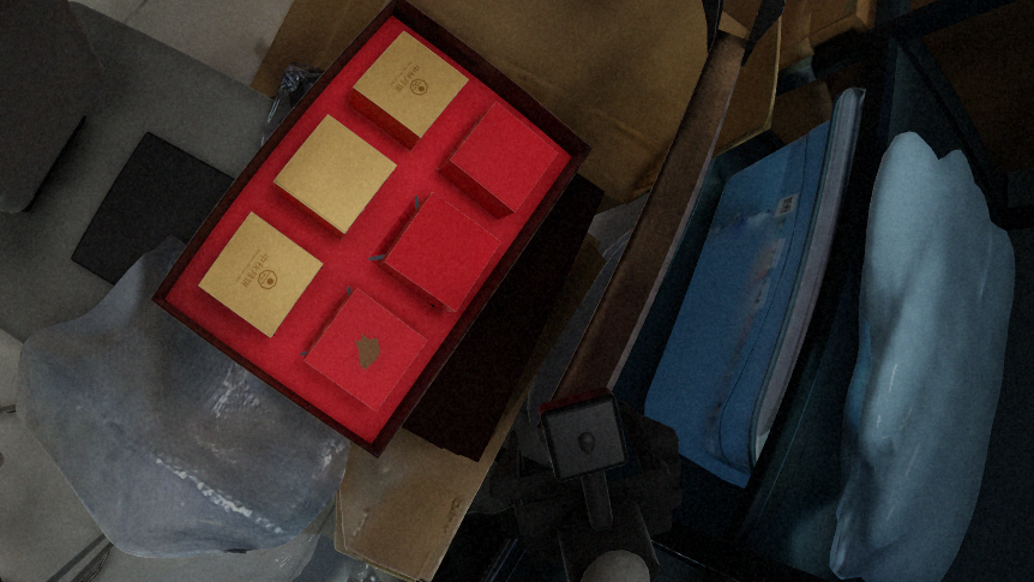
I'm about to grab the gold-topped box at pixel <269, 277>. How wide is it? Roughly 80 millimeters.
Do you know how wide the red box at pixel <362, 342> is? I'd put it at 81 millimeters.
Depth-wise, which is further back, the brown container at pixel <466, 53> or the bag at pixel <927, 324>? The brown container, it's more distant.
Let me know the depth of the brown lid at pixel <644, 277>. The depth is 383 millimeters.
